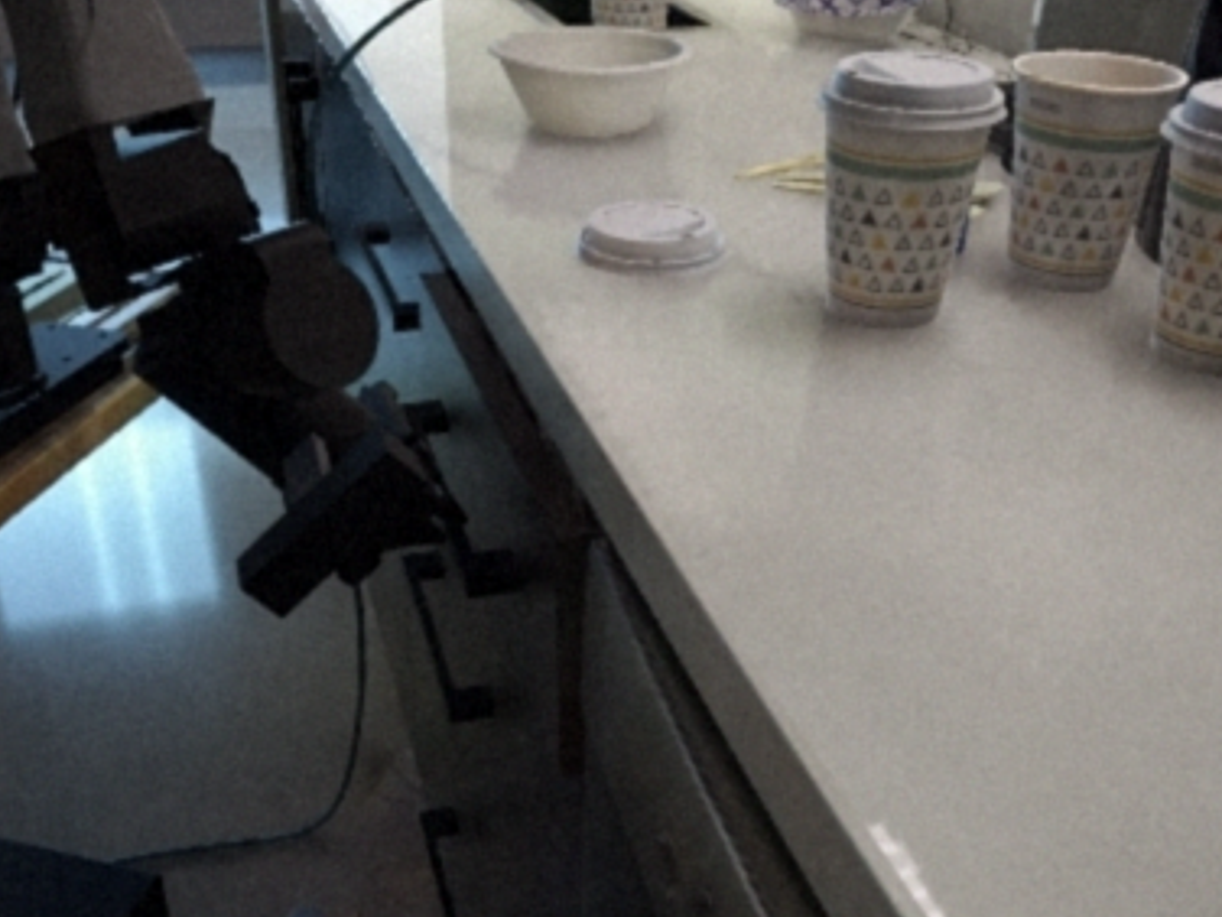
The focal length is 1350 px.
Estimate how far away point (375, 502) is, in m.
0.58
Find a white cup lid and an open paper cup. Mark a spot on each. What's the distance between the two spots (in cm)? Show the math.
White cup lid: pixel (625, 245), depth: about 76.9 cm
Open paper cup: pixel (1067, 225), depth: about 72.7 cm
Offset in the image plane: about 23.6 cm
Depth offset = 76.9 - 72.7 = 4.2 cm
Total distance = sqrt(offset in the image plane^2 + depth offset^2) = sqrt(23.6^2 + 4.2^2) = 24.0 cm
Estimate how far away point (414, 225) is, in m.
1.02
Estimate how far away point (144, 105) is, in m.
0.58
